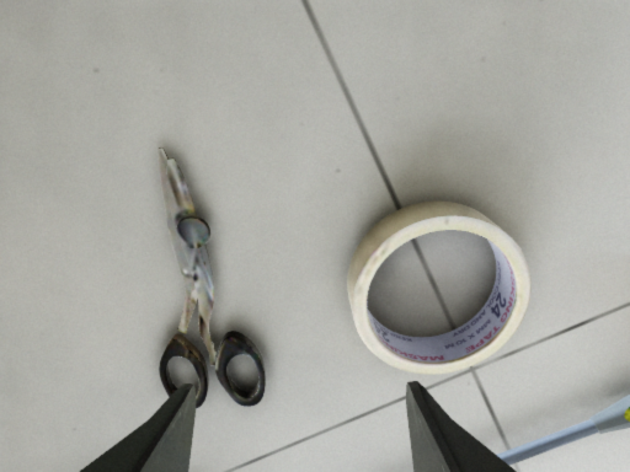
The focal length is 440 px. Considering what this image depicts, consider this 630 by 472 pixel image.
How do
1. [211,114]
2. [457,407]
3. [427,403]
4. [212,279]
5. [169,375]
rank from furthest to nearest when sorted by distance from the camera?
[457,407]
[169,375]
[212,279]
[211,114]
[427,403]

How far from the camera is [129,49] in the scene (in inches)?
7.89

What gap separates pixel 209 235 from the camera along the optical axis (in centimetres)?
22.8

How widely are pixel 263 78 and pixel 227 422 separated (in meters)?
0.21

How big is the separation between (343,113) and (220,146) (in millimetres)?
63

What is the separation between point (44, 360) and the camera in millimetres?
258

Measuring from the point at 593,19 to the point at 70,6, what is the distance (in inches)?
9.29

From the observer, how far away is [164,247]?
23.5 centimetres

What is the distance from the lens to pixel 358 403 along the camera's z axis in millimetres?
278

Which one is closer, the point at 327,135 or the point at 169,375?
the point at 327,135

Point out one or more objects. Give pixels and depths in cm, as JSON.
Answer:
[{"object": "black scissors", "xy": [174, 192], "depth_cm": 22.0}, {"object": "cream masking tape roll", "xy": [508, 275], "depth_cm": 23.0}]

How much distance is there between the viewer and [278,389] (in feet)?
0.89

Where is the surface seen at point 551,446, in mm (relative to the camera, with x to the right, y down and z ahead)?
(149, 133, 277)

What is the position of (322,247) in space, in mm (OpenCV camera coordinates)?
(4, 6, 239)

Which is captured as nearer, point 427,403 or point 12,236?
point 427,403

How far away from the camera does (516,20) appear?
0.20 m

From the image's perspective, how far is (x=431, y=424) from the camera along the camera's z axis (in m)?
0.15

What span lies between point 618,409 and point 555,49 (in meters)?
0.22
